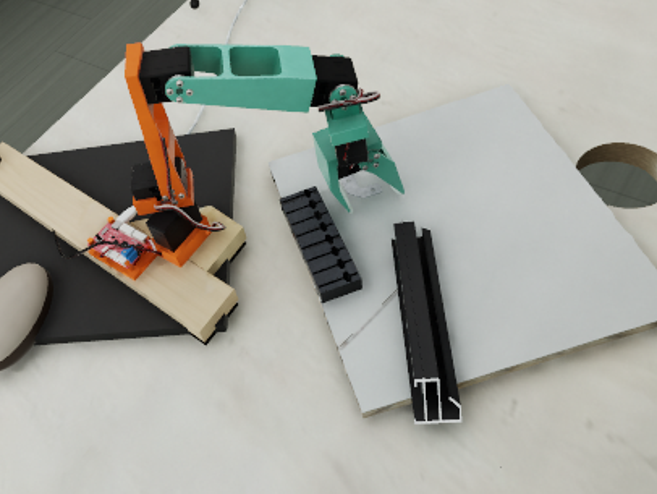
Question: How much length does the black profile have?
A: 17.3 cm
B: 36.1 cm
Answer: A: 17.3 cm

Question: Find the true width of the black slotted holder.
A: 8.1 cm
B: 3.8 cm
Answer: B: 3.8 cm

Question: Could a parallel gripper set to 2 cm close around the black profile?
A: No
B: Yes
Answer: A: No

